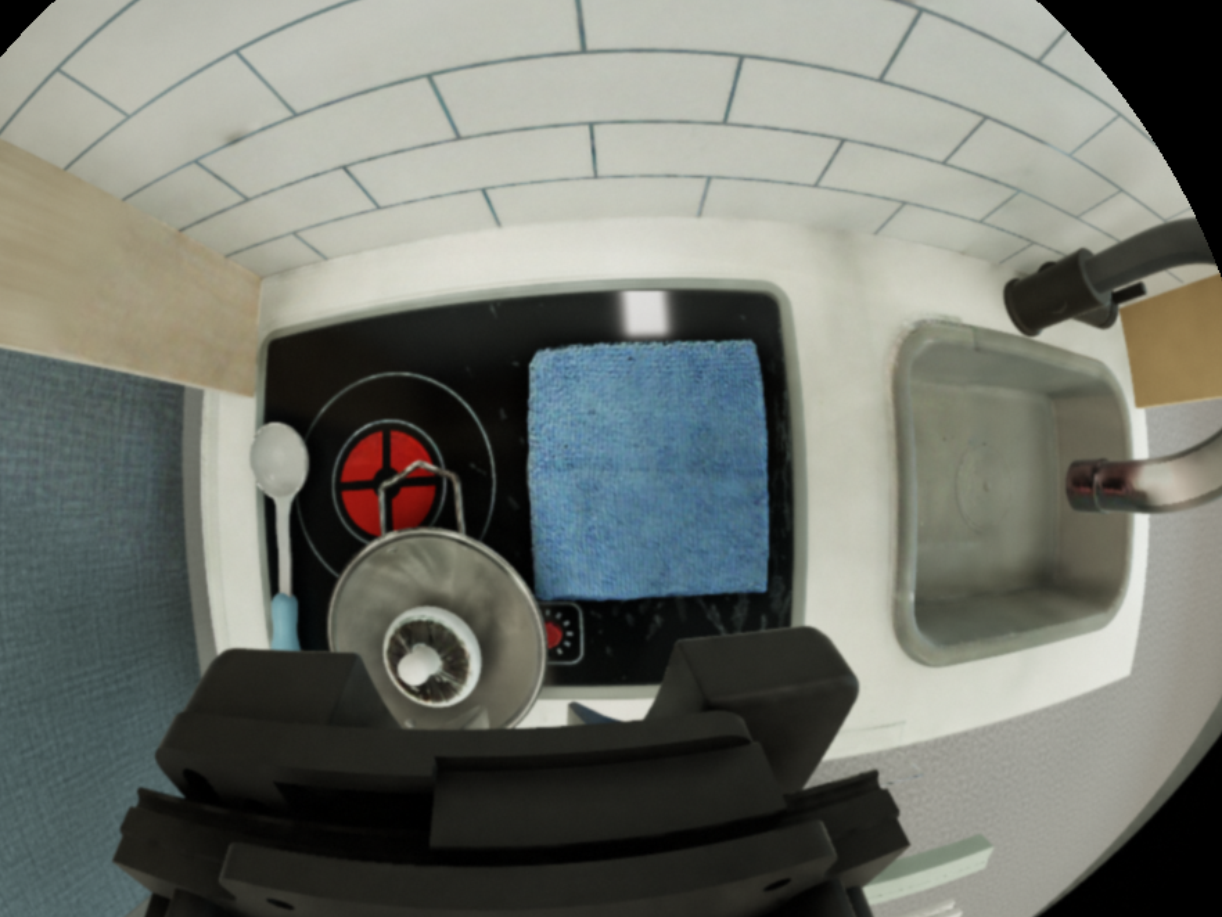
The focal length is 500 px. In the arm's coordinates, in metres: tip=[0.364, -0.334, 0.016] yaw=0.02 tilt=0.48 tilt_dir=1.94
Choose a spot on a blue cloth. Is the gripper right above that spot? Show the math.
Blue cloth: pixel (618, 521)
Going straight down, the gripper lands at: (541, 677)
Offset right in the image: about 0.032 m
Offset up in the image: about 0.059 m
Image right, in the arm's axes = (cos(yaw), sin(yaw)) = (cos(0.02), sin(0.02)) = (1.000, 0.020)
Image up, in the arm's axes = (-sin(yaw), cos(yaw)) = (-0.020, 1.000)
Move = offset right * image right + offset up * image up = 0.032 * (1.000, 0.020) + 0.059 * (-0.020, 1.000) = (0.031, 0.060) m
Target = tip + move = (0.364, -0.334) + (0.031, 0.060) = (0.395, -0.274) m
Distance to move = sqrt(0.031^2 + 0.060^2) = 0.068 m
Lined up (within 0.02 m)? 0.068 >= 0.02, so no
